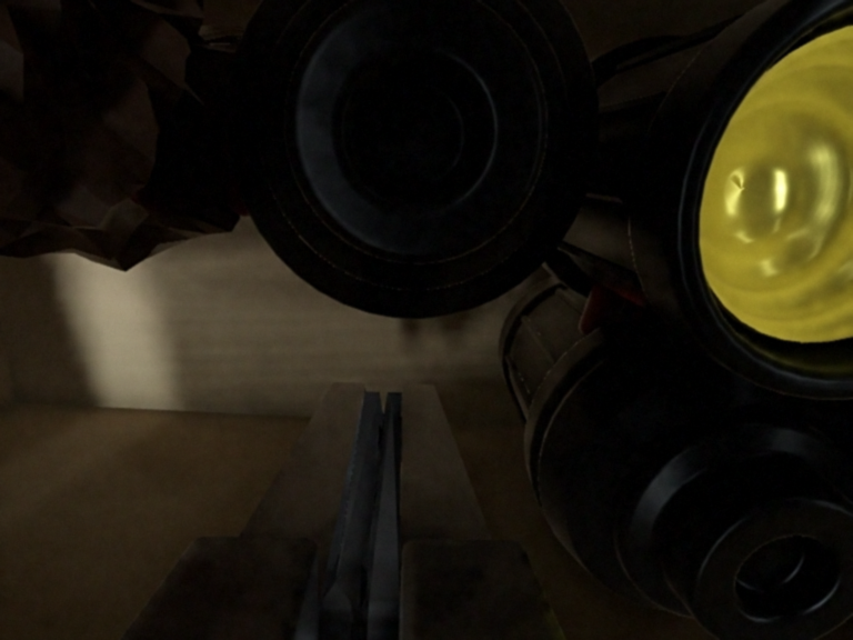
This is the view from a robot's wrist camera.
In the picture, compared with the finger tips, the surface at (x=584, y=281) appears higher.
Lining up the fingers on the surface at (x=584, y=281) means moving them 1.2 inches right and 0.8 inches up.
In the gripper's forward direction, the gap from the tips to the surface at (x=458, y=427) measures 1.7 inches.
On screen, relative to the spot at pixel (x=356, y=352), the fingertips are lower.
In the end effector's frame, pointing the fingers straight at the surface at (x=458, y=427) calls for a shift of 0.6 inches right and 0.7 inches down.
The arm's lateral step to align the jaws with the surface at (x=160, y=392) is 2.0 inches left.
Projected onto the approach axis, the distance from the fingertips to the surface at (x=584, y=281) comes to 0.4 inches.
